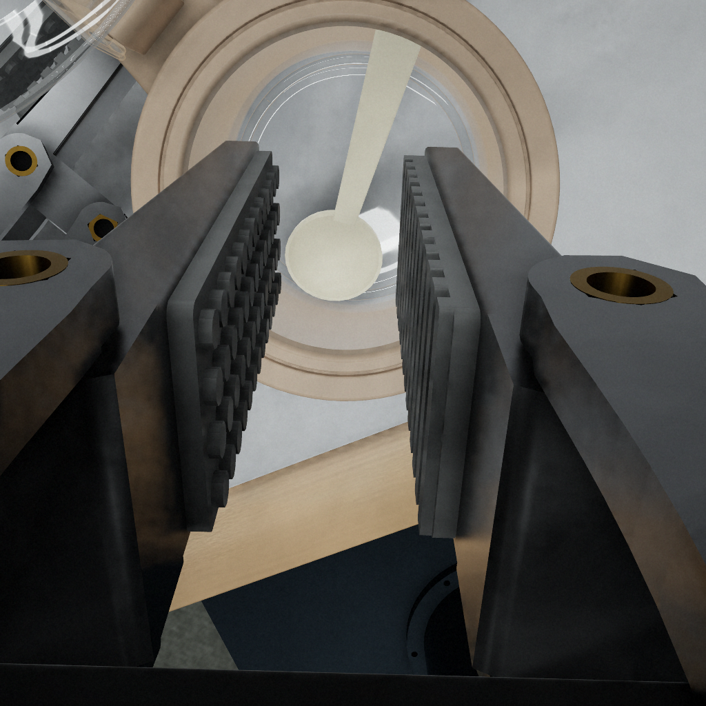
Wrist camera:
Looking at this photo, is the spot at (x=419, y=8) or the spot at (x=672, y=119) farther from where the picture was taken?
spot at (x=672, y=119)
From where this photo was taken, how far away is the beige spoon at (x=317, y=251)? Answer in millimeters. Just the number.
223
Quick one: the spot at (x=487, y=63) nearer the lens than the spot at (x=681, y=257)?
Yes
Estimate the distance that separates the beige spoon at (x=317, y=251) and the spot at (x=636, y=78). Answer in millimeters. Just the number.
108
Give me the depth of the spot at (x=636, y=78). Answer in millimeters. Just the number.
218
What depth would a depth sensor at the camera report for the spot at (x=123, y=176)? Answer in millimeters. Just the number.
228
